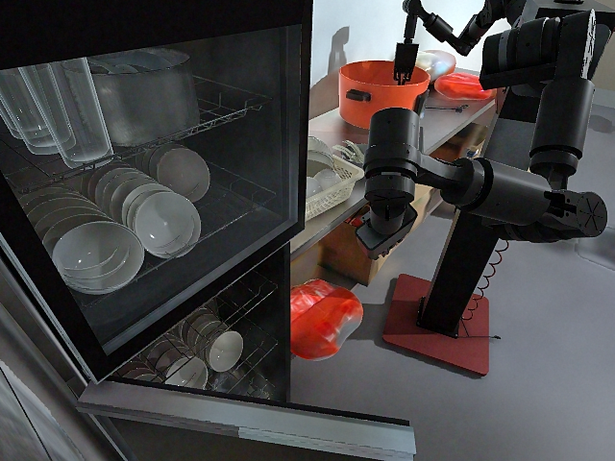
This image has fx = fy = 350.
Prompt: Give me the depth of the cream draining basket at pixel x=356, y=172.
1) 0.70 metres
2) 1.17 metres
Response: 2

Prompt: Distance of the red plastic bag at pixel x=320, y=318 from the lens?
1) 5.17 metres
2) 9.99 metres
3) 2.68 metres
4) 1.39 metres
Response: 4

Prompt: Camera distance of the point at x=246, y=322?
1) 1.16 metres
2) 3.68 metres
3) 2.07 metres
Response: 1

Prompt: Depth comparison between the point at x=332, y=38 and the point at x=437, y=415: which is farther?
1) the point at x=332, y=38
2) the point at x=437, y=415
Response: 1

